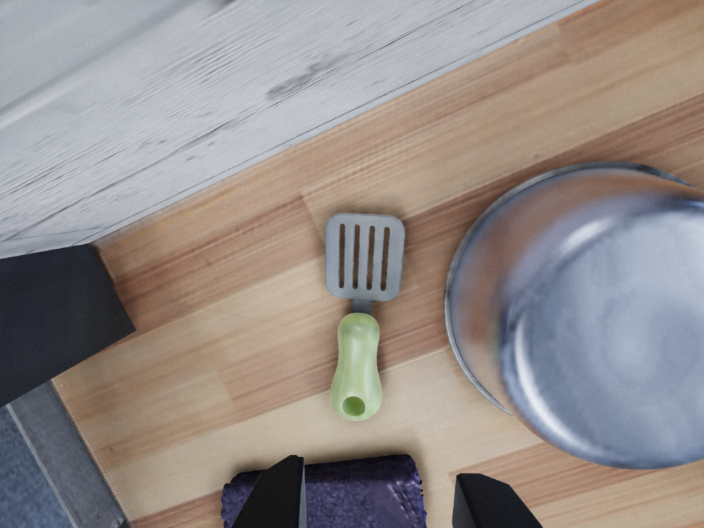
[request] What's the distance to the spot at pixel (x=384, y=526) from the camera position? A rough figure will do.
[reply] around 19 cm
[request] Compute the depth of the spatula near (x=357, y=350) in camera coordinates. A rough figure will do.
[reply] around 17 cm
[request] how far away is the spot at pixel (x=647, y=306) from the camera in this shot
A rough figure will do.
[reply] around 13 cm
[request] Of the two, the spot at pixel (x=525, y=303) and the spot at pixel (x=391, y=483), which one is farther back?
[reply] the spot at pixel (x=391, y=483)
